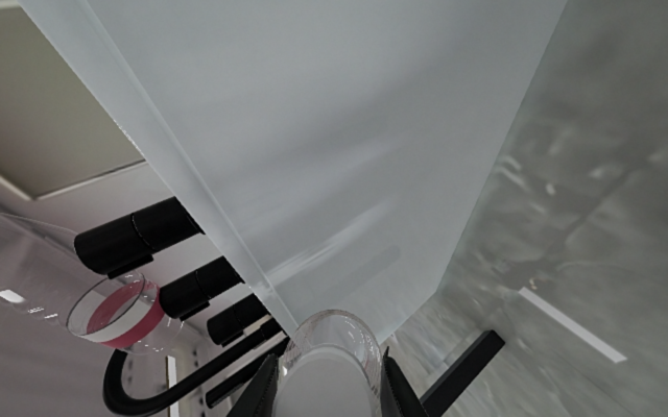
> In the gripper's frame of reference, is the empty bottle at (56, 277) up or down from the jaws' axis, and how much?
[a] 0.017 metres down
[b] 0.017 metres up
a
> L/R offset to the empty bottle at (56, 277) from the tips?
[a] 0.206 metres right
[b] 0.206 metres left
b
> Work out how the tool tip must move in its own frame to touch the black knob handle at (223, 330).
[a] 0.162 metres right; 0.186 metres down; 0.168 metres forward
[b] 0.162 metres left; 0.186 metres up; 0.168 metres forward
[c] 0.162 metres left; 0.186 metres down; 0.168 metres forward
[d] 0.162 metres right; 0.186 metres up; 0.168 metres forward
c
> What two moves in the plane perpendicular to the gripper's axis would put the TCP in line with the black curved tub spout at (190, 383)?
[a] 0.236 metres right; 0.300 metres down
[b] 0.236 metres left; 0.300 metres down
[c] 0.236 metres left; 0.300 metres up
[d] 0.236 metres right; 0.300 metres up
b
